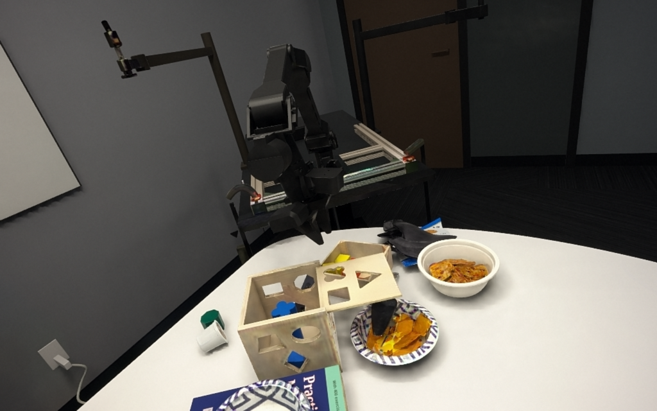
How much distance separates the camera from the small white cup at (208,337)?
Roughly 0.67 m
What depth would a depth sensor at the camera report for the spot at pixel (44,21)?
Roughly 1.38 m
What's the depth to the spot at pixel (2,106)?
Roughly 1.27 m
